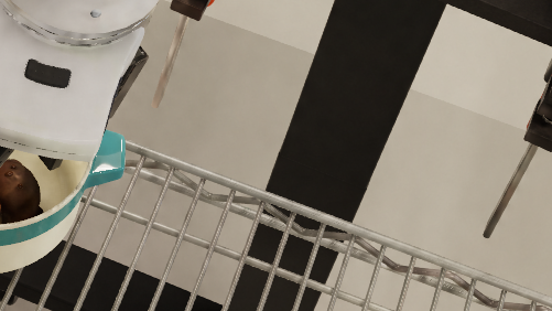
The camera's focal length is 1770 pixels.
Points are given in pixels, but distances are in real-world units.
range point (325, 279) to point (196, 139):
0.5 m
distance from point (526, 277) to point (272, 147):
0.3 m
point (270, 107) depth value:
2.1 m
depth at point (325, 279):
1.6 m
